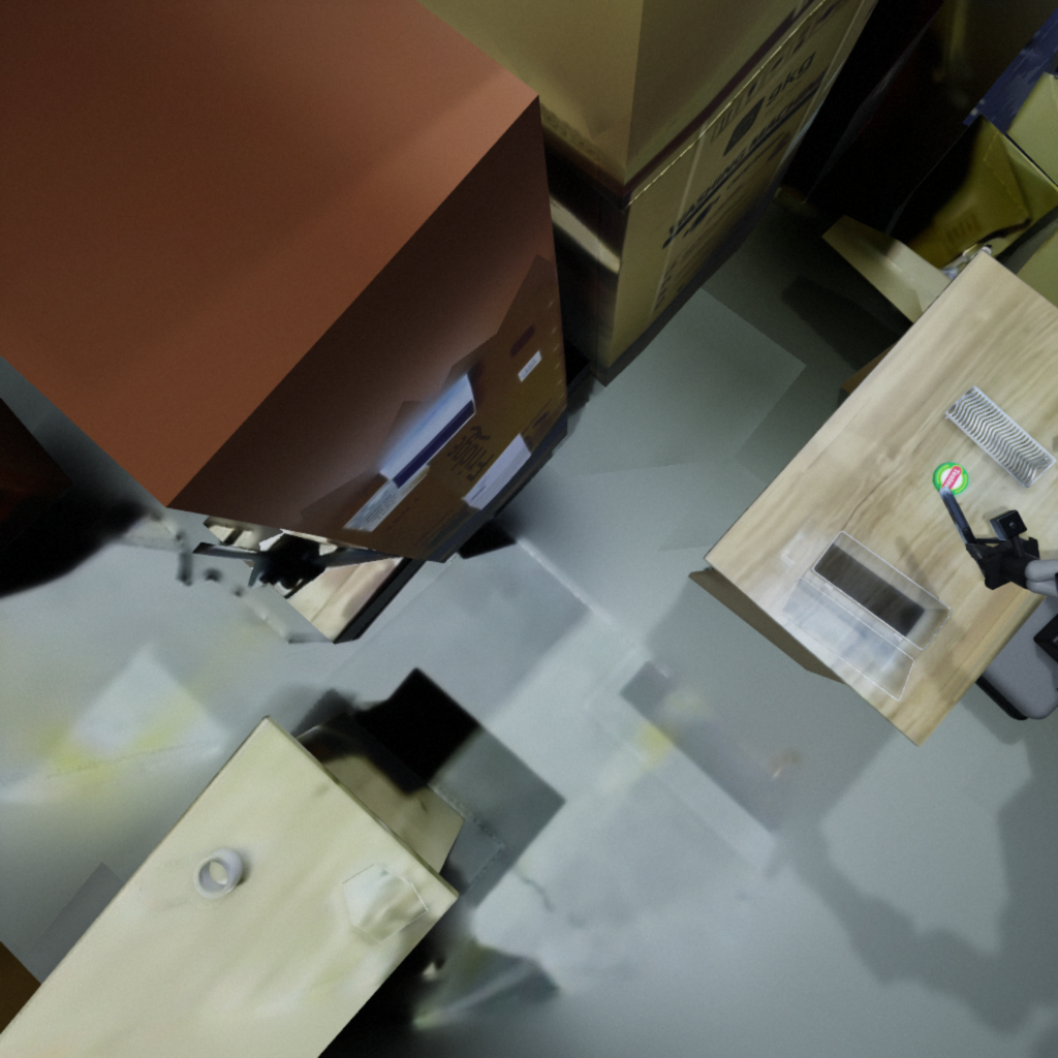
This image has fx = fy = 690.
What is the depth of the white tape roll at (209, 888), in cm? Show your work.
Actual size ~ 8.7 cm
Edge pixels: (204, 858), (231, 888)
Size in pixels = sqrt((231 - 204)**2 + (888 - 858)**2) = 40 px
Depth = focal length * actual size / size in pixels = 690 * 8.7 / 40 = 150.1 cm
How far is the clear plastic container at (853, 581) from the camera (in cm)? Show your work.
Actual size ~ 10.7 cm
Edge pixels: (865, 611), (896, 569)
Size in pixels = sqrt((896 - 865)**2 + (611 - 569)**2) = 52 px
Depth = focal length * actual size / size in pixels = 690 * 10.7 / 52 = 142.0 cm
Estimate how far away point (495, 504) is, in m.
2.097
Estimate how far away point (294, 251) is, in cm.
70.8
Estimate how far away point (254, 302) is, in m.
0.707
